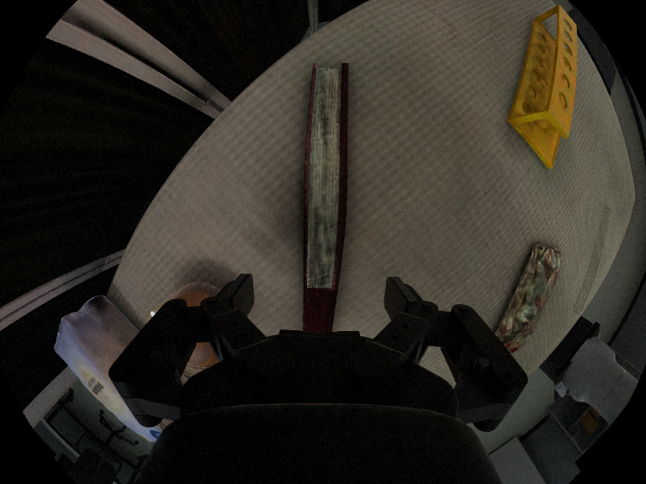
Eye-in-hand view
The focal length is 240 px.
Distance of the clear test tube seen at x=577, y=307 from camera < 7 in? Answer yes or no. No
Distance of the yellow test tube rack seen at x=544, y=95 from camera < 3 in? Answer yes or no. No
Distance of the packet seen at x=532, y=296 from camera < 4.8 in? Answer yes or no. No
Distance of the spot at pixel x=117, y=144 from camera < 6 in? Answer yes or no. No
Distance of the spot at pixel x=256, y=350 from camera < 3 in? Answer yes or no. Yes
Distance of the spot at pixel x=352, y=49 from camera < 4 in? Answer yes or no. No
